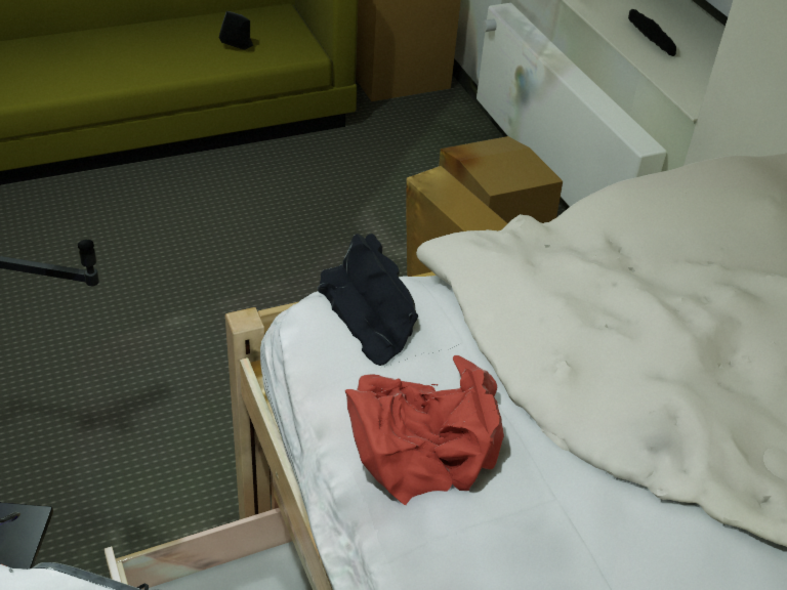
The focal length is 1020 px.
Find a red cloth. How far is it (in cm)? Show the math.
Position in the image: (390, 425)
Endpoints: (356, 445), (500, 415)
Size in the image = sqrt((500 - 356)**2 + (445 - 415)**2) = 147 px
Real size ~ 22.6 cm
Distance = focal length * real size / size in the image = 1020 * 22.6 / 147 = 156.8 cm
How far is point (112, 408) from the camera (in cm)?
319.0
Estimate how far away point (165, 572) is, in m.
2.370
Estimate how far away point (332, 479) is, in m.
1.625
